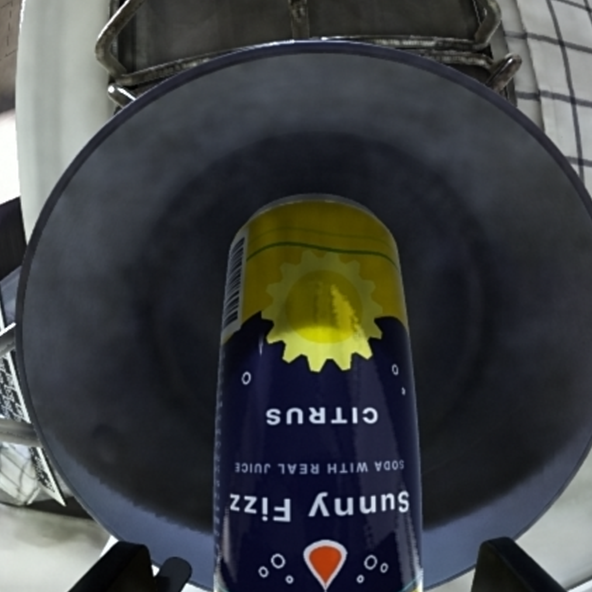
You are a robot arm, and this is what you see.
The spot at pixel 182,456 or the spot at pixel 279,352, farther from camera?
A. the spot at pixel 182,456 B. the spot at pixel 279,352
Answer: A. the spot at pixel 182,456
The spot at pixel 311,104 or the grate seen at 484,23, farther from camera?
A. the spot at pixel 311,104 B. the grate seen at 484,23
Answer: B. the grate seen at 484,23
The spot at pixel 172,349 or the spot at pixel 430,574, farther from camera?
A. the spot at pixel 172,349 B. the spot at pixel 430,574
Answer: A. the spot at pixel 172,349
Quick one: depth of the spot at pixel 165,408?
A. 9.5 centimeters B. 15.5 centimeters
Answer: B. 15.5 centimeters
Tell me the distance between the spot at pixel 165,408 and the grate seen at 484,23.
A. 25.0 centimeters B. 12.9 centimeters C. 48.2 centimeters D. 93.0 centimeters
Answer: A. 25.0 centimeters
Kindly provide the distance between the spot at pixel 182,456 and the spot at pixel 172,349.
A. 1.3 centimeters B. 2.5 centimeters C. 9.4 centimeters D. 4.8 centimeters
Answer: D. 4.8 centimeters
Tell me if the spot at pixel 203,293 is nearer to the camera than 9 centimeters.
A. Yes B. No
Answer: B. No
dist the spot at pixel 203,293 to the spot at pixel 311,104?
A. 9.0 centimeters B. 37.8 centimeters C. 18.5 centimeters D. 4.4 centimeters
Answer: A. 9.0 centimeters
